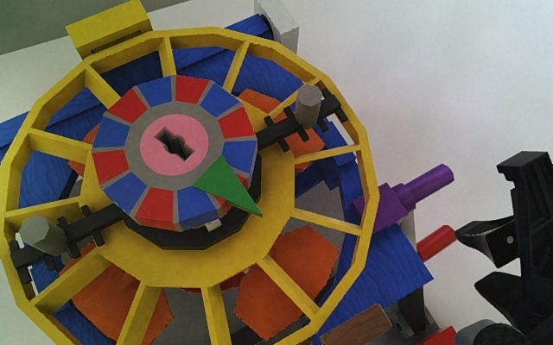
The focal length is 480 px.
The guide wheel at (133, 260) is it farther from camera than the purple rod at (423, 189)? Yes or no?
no
How far is the spot at pixel (122, 48) from where the picture was taken? Answer in cm.
32.2
So how far away from us is the spot at pixel (155, 195) in this picture? Answer in cm.
23.1
Which sits in front relative to the camera, the spot at pixel (460, 161) or the spot at pixel (105, 177)?
spot at pixel (105, 177)
What's the depth to the spot at pixel (548, 93)? Answer in cm.
58.6
